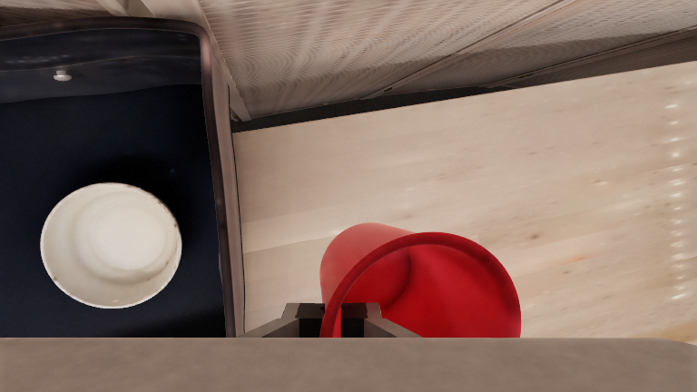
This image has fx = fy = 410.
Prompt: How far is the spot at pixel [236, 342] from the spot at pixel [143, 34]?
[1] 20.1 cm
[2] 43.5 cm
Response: 1

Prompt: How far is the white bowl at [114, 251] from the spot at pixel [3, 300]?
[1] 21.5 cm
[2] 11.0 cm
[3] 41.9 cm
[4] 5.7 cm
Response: 2

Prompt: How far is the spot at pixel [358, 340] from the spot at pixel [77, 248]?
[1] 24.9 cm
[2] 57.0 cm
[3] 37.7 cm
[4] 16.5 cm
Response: 3

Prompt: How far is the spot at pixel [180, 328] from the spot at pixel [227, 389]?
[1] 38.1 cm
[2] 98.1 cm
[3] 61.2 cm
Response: 1

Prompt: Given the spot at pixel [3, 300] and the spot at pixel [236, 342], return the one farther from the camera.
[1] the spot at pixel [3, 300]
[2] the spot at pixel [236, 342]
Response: 1

